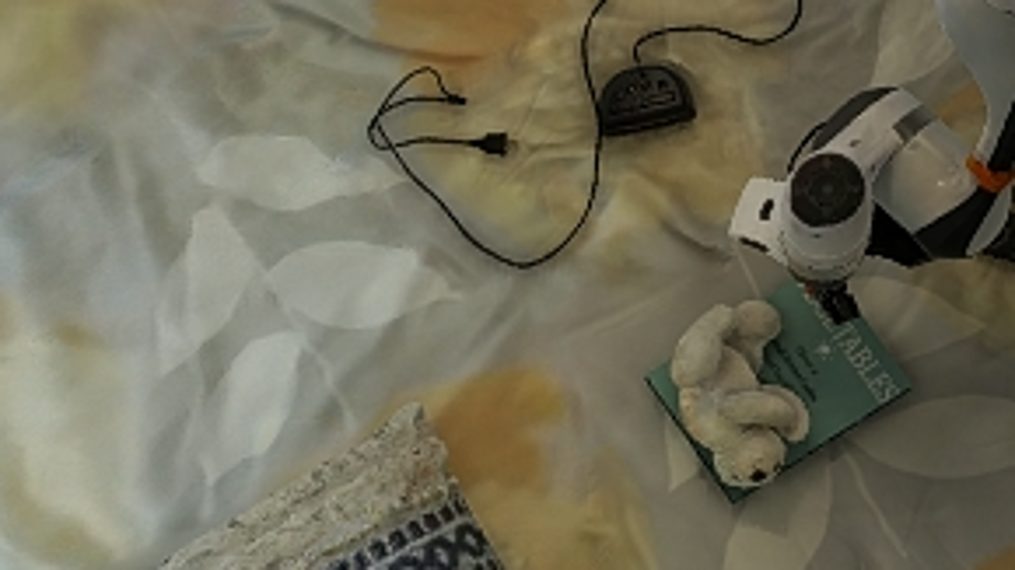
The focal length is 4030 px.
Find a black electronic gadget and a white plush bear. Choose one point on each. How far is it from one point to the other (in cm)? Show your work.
Black electronic gadget: at (652, 82), depth ≈ 422.8 cm
White plush bear: at (722, 414), depth ≈ 407.6 cm
Offset in the image plane ≈ 36.0 cm
Depth offset = 422.8 - 407.6 = 15.2 cm
Straight-line distance = sqrt(offset in the image plane^2 + depth offset^2) = sqrt(36.0^2 + 15.2^2) = 39.1 cm
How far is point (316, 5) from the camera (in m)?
4.354
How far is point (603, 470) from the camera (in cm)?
419.5
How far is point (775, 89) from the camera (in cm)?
422.2
